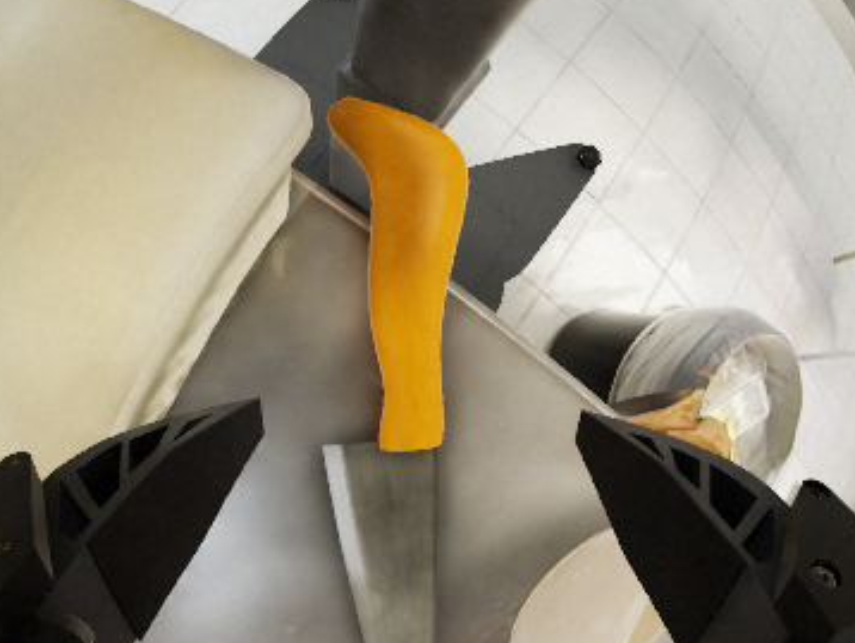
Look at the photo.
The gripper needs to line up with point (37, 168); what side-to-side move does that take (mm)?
Just about 140 millimeters left.
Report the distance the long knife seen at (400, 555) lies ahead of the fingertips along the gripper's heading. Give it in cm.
About 4.2 centimeters, forward only.
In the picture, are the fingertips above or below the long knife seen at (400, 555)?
In the picture, the fingertips are above the long knife seen at (400, 555).
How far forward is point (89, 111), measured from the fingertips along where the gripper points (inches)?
1.3 inches more.
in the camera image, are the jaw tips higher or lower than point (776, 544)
The jaw tips are higher in the camera image.
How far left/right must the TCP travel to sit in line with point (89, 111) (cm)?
Maybe 11.9 centimeters left.
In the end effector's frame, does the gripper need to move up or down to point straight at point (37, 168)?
Go up.
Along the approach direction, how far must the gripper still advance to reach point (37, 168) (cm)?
Close to 2.6 centimeters.
